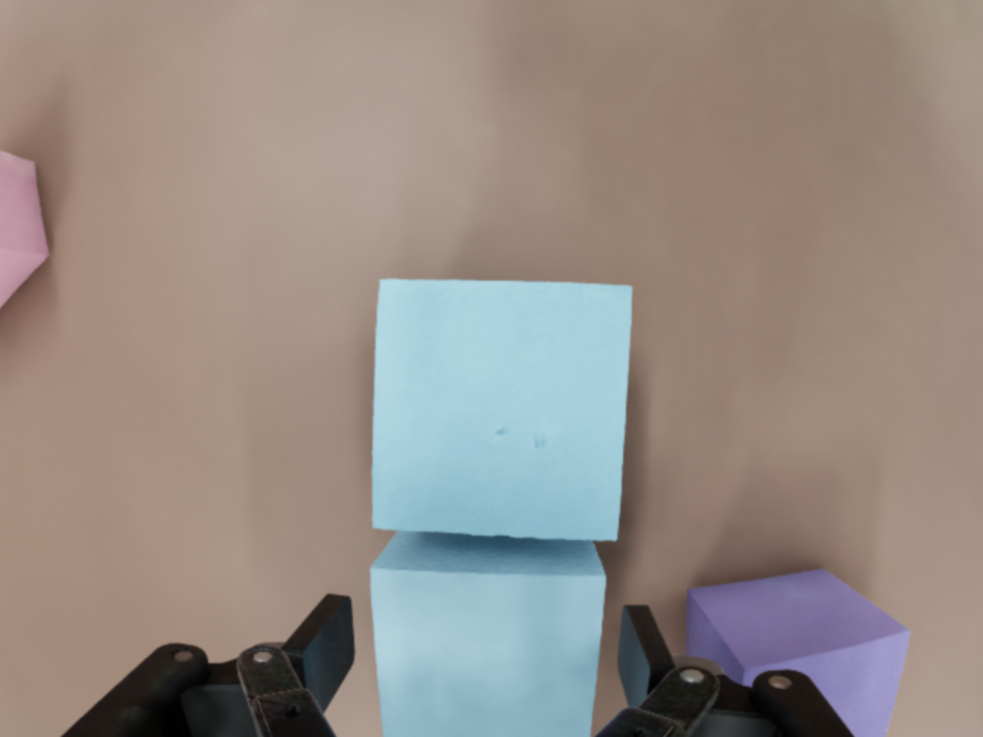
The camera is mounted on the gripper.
**Question:** left shift needed to align gripper with the surface at (762,498)? (Y/N)
**Answer:** N

**Question:** how far till the fingertips are even with the surface at (762,498)
**Answer:** Around 1.3 in to go.

**Question:** Distance from the end of the fingers to the surface at (118,166), please.
**Answer:** Roughly 9.6 in.

